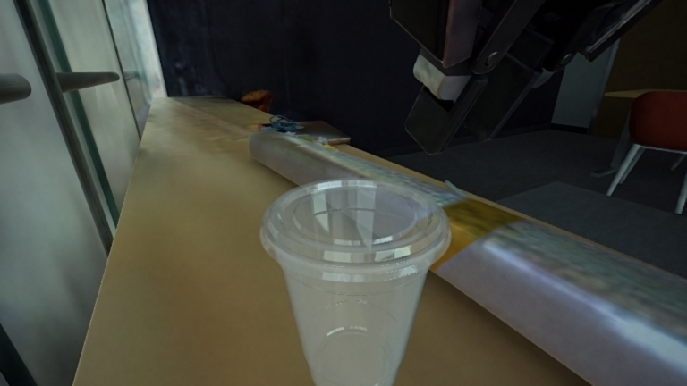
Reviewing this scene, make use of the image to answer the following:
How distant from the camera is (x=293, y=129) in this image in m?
0.845

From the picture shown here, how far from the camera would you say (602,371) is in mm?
146

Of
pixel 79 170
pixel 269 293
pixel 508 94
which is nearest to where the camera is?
pixel 508 94

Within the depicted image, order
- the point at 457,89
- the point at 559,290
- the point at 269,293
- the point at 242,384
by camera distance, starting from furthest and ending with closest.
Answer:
1. the point at 269,293
2. the point at 242,384
3. the point at 559,290
4. the point at 457,89

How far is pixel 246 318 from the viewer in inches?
9.08

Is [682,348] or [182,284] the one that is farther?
[182,284]

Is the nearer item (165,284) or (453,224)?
(453,224)

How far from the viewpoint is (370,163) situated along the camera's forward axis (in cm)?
36.4

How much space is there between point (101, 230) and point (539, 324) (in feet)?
2.111

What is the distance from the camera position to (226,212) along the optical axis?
1.324 ft

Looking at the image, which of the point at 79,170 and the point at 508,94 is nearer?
the point at 508,94

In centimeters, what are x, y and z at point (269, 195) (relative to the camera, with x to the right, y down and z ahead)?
(-11.3, 0.3, 45.7)

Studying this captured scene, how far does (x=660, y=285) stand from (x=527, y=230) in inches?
2.57

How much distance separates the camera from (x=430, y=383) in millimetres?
182

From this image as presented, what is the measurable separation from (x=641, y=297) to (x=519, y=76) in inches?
4.68

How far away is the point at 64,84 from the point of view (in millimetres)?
548

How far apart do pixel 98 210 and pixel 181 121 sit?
0.698 metres

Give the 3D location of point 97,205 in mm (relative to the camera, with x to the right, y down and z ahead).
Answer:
(-441, 23, 536)

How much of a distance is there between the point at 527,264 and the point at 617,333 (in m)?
0.047

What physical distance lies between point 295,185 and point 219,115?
37.15 inches

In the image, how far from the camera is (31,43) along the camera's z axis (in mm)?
407

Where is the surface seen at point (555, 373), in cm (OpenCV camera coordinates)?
(13.3, 11.4, 18.7)

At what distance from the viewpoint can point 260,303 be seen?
24.5cm
